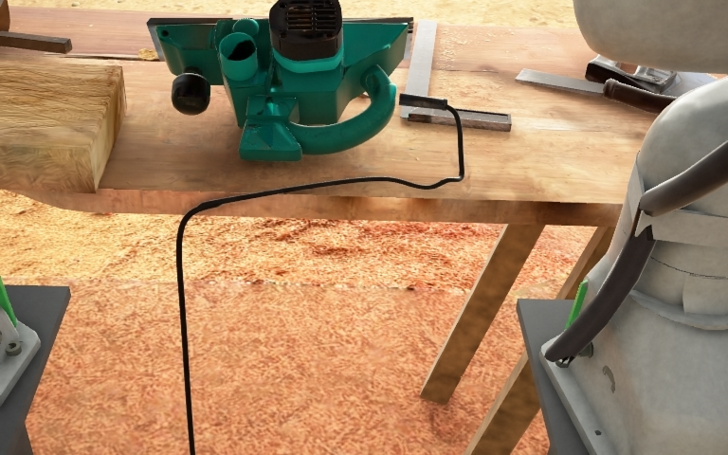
Question: how far away is the chisel @ 653,100 from the camera in this shot
Answer: Roughly 109.4 cm.

Question: Which sits in front relative to the camera, the brown wooden marking gauge @ 5,36 or the teal electric hand planer @ 314,55?
Answer: The teal electric hand planer.

Question: Which would the camera see as farther away: the try square @ 421,87 or pixel 703,362?
Answer: The try square @ 421,87.

Question: For the log: distance between the try square @ 421,87 and the brown wooden marking gauge @ 5,36?
Answer: Roughly 54.9 cm.

Question: Estimate the camera's range to pixel 702,170.
Answer: Roughly 48.5 cm.

Question: From where this photo was taken, how far away is pixel 686,100?
Answer: Roughly 60.7 cm.

